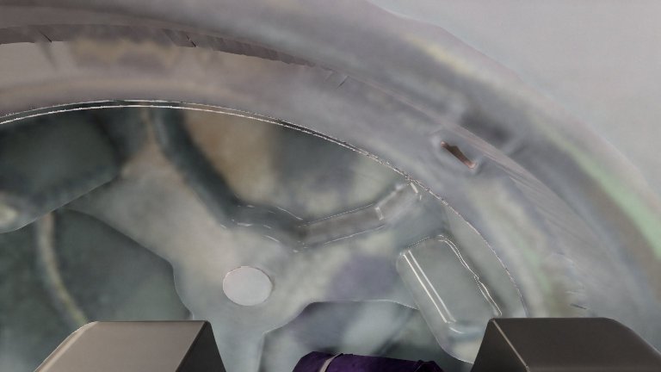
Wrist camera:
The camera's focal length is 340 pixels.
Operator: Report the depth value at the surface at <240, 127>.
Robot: Around 0.165 m
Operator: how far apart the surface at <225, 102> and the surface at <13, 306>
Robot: Around 0.185 m
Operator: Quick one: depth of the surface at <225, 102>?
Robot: Around 0.071 m
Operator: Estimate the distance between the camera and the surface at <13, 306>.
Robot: Around 0.169 m
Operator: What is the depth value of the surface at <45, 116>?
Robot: Around 0.118 m
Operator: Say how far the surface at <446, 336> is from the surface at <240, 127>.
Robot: Around 0.129 m
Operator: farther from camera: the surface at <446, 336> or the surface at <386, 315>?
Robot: The surface at <386, 315>
